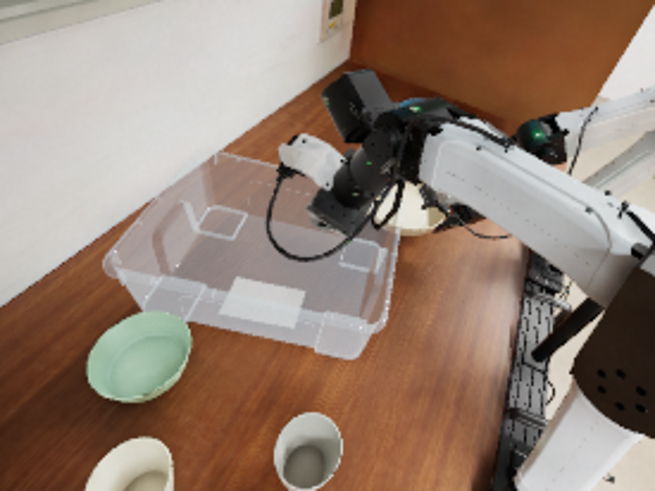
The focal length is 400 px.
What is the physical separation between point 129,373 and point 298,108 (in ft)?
2.419

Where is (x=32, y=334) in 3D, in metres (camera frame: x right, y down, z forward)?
(-0.394, 0.107, 0.682)

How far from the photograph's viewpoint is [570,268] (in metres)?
0.255

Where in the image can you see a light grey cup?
[301,473]

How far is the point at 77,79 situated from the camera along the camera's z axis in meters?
0.593

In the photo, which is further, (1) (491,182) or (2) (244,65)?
(2) (244,65)

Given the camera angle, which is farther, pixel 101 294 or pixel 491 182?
pixel 101 294

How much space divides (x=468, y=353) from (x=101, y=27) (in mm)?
747

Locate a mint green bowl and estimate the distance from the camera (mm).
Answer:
(151, 370), 654 mm

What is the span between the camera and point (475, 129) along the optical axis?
11.49 inches

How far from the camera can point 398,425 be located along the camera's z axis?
0.620 meters

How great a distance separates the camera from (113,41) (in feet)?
1.972

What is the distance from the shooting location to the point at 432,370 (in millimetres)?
669

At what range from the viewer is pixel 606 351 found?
0.241 m

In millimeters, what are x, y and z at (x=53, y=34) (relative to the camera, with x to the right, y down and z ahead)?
(-331, -275, 534)

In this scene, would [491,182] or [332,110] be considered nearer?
[491,182]

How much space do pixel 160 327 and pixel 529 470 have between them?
0.526m

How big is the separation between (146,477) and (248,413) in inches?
4.88

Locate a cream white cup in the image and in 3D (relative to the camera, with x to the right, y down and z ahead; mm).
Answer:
[132, 487], at (-209, 266, 575)

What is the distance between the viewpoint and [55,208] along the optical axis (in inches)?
27.00
